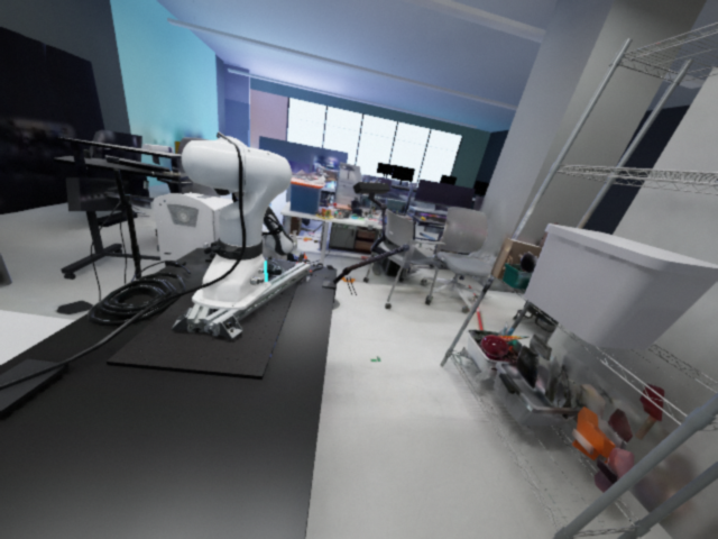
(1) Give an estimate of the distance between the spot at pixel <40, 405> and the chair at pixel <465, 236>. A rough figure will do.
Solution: Approx. 286 cm.
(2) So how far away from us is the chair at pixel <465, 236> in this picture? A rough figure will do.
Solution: Approx. 268 cm.
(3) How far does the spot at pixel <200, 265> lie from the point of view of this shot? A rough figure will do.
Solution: Approx. 95 cm.
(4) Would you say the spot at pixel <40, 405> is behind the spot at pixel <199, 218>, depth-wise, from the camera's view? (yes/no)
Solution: No.
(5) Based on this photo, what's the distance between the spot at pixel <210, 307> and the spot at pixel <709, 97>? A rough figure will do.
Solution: Approx. 205 cm.
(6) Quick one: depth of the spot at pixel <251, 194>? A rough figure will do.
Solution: Approx. 66 cm.
